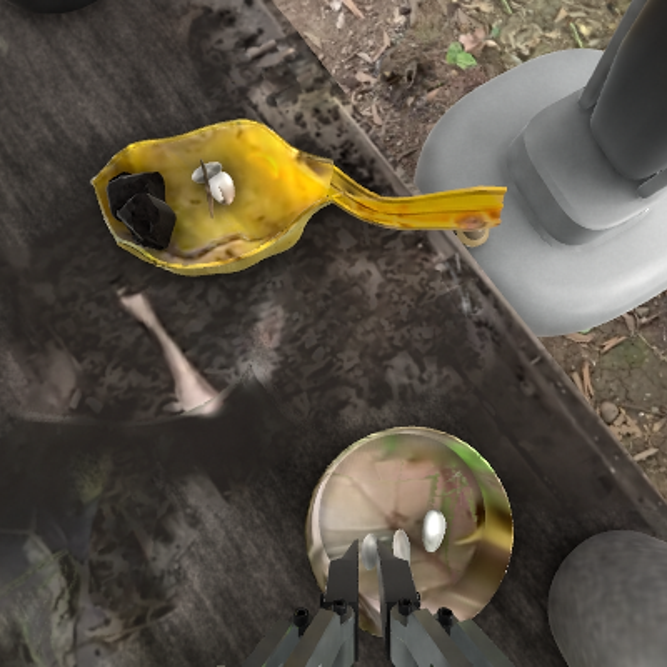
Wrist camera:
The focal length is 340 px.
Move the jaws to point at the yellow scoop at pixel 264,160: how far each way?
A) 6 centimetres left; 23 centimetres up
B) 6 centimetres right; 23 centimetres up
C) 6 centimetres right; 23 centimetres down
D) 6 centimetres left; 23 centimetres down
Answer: A
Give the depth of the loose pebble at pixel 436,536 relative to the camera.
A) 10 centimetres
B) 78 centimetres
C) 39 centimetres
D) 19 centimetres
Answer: D
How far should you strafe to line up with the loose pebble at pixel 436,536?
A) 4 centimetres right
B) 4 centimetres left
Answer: A
